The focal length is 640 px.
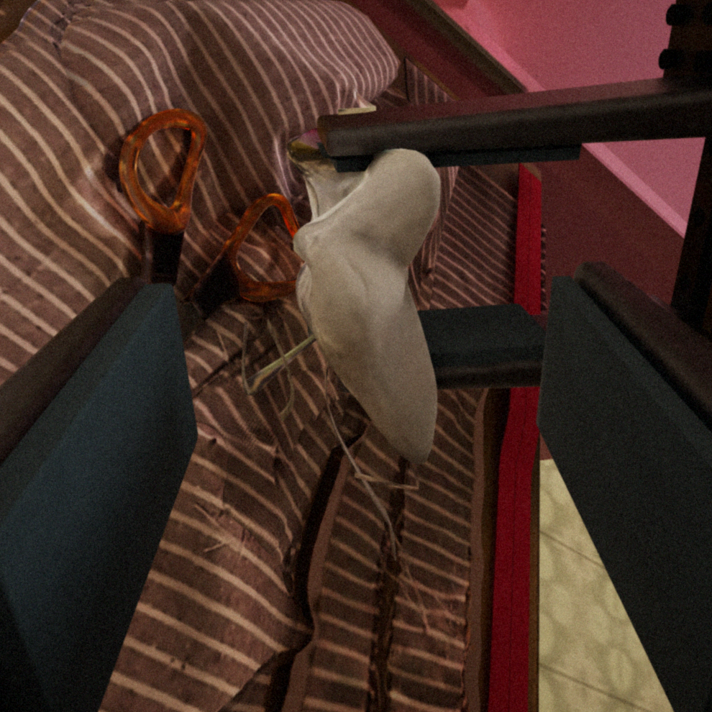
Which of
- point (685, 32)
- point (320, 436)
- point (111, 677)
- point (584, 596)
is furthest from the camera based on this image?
point (584, 596)

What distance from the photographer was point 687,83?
116mm

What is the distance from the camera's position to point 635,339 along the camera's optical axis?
59 mm

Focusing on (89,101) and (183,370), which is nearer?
(183,370)

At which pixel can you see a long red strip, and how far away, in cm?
(506, 623), 30.7 cm

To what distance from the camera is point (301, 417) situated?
0.257 metres

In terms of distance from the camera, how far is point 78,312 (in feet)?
0.704

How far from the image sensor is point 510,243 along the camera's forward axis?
17.76 inches

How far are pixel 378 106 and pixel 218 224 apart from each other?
15.8 cm

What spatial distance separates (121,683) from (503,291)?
1.044 ft

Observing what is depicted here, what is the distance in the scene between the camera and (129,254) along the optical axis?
238mm

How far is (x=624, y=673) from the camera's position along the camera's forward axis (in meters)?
1.584

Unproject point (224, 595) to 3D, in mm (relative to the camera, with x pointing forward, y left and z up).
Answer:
(210, 43, -78)

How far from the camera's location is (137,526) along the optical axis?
6.0cm

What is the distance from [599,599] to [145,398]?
1.801 meters

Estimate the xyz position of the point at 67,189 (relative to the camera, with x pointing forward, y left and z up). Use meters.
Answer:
(0.230, 0.103, 0.060)

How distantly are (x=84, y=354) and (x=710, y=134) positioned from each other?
108mm

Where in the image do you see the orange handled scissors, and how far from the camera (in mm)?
[156, 262], 235 mm

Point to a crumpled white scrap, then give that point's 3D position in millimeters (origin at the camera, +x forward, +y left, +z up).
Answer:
(354, 301), at (83, 0, 7)

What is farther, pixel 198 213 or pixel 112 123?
pixel 198 213
